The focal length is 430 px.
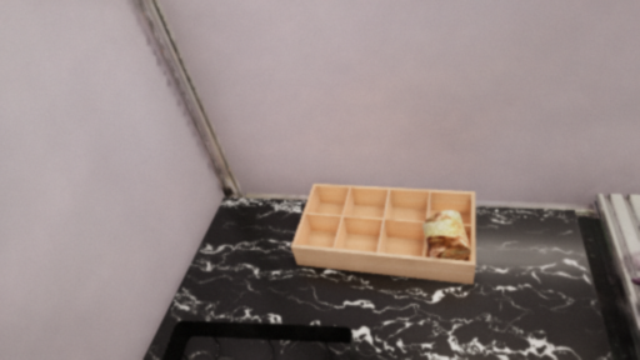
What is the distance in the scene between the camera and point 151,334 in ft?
2.525

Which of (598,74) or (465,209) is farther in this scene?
(465,209)

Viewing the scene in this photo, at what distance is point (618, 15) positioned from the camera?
59.3 centimetres

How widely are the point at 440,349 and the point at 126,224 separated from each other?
533 millimetres

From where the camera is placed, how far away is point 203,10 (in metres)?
0.719

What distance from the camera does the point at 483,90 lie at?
2.347ft

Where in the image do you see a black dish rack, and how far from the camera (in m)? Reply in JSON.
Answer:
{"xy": [178, 334], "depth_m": 0.644}

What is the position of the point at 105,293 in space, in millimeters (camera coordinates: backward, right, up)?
(-660, -332, -175)

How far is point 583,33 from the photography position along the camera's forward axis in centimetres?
61.9

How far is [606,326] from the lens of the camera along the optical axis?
0.626 metres

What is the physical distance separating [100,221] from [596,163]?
33.33 inches

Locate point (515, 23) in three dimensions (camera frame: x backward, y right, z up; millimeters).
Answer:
(-628, 288, 231)

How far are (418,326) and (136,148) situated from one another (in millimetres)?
547

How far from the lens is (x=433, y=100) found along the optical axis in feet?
2.456

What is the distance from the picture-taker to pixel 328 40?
71.0 centimetres

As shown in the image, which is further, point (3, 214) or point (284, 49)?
point (284, 49)

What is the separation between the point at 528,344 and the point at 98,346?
63.8 centimetres

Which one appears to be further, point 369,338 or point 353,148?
point 353,148

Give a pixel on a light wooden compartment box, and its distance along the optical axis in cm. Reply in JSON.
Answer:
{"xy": [380, 228], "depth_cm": 77.9}
